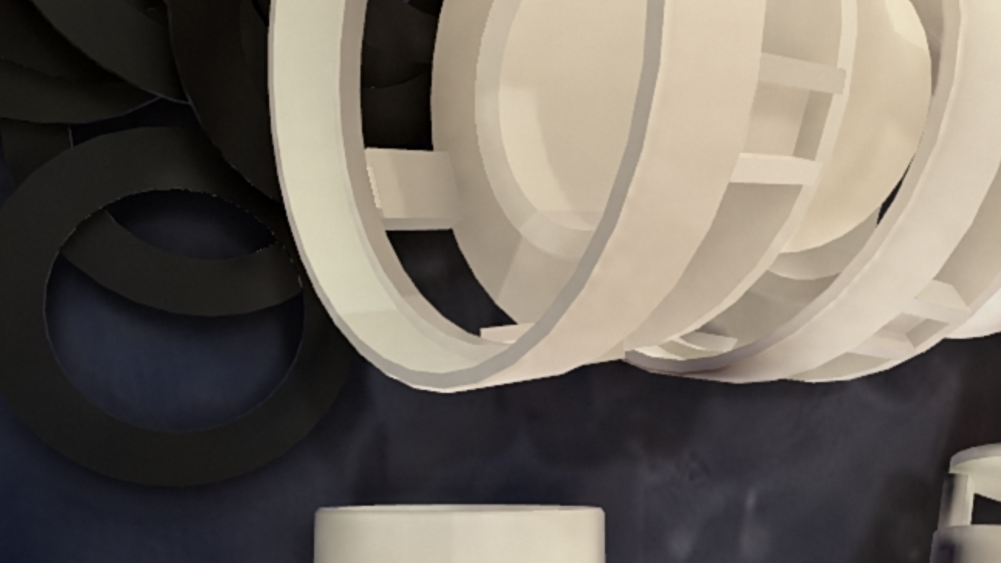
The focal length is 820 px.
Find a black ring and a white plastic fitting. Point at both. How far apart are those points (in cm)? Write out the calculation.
Black ring: pixel (174, 150), depth ≈ 14.2 cm
White plastic fitting: pixel (695, 164), depth ≈ 7.8 cm
Gap across the image ≈ 7.7 cm
Depth gap = 14.2 − 7.8 = 6.4 cm
Total distance = √(gap across the image² + depth gap²) = √(7.7² + 6.4²) = 10.0 cm
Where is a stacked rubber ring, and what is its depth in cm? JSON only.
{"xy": [256, 271], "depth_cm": 15.2}
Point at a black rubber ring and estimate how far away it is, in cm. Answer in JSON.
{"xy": [215, 85], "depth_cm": 12.8}
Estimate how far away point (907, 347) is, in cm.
12.9
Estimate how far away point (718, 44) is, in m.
0.074
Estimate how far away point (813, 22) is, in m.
0.091
